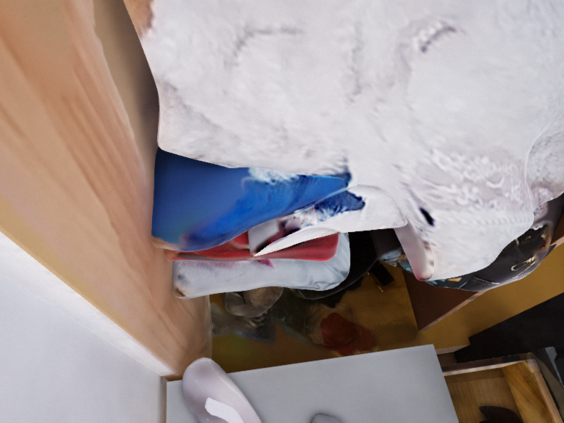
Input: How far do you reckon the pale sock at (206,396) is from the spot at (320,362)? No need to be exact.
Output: The spot at (320,362) lies at a distance from the pale sock at (206,396) of about 15cm.
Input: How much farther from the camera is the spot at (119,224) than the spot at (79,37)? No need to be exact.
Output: The spot at (119,224) is farther from the camera than the spot at (79,37) by 6cm.
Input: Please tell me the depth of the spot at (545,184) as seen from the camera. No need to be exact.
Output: Relative to the camera, the spot at (545,184) sits at a depth of 41cm.
